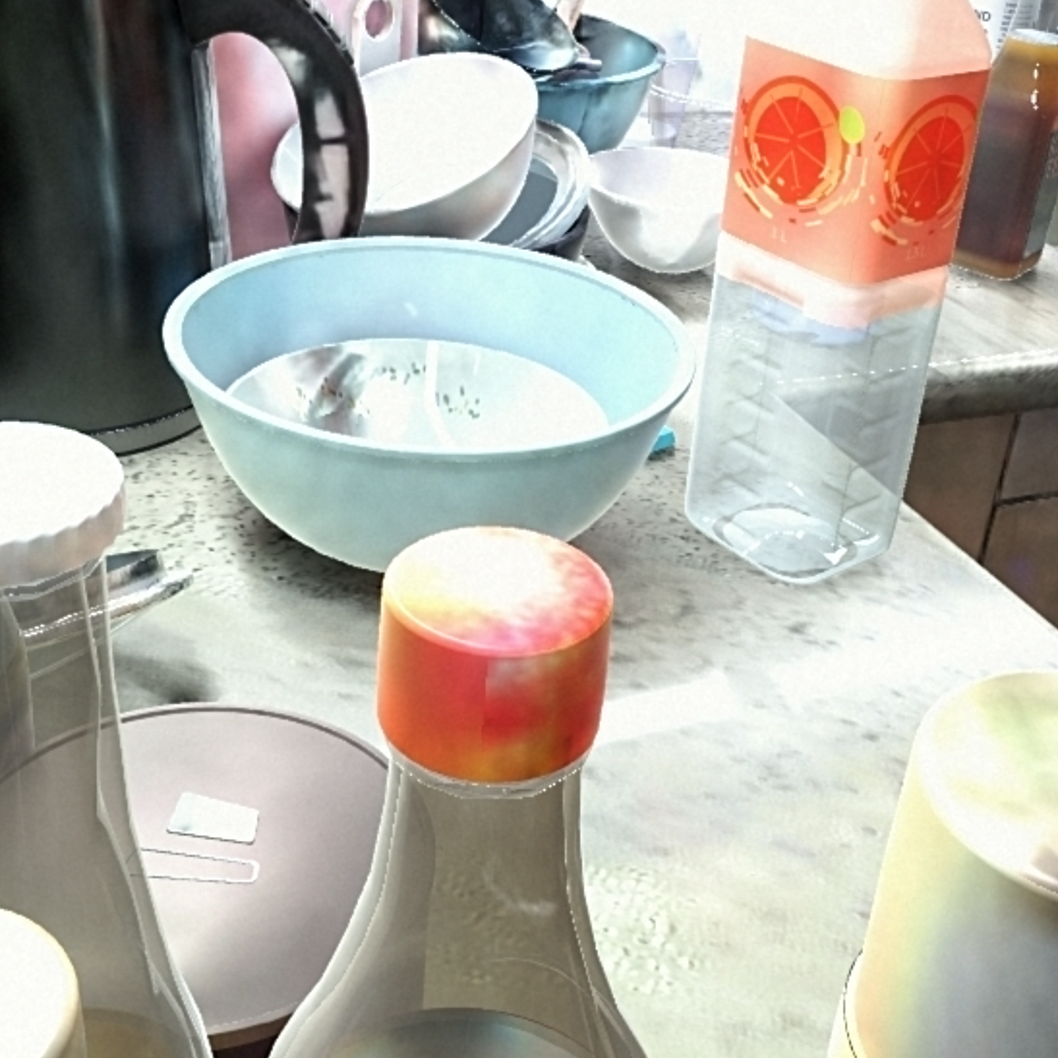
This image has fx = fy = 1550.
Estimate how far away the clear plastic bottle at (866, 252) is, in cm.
64.8
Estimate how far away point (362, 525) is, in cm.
59.2
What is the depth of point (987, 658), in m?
0.65
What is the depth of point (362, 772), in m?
0.34
